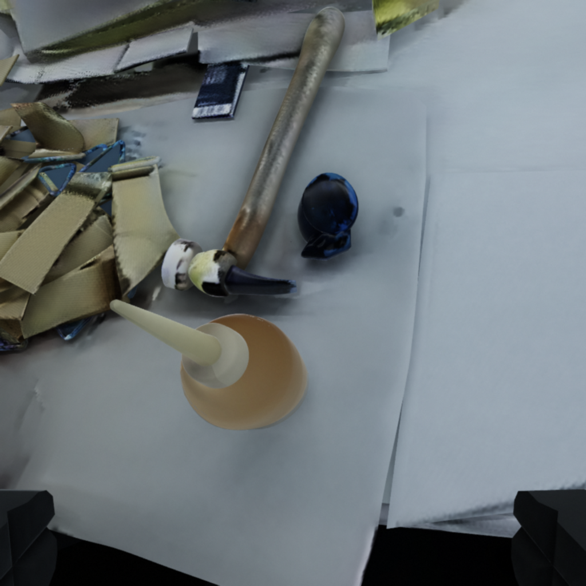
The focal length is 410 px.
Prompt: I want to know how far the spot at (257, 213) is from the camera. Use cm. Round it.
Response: 31 cm

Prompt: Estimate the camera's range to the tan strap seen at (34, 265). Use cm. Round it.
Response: 32 cm

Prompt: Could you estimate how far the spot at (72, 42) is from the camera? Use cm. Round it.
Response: 41 cm

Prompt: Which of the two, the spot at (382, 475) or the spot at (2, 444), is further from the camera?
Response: the spot at (2, 444)

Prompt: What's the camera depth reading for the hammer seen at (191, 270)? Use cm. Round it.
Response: 30 cm

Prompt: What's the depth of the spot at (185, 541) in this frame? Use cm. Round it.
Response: 27 cm

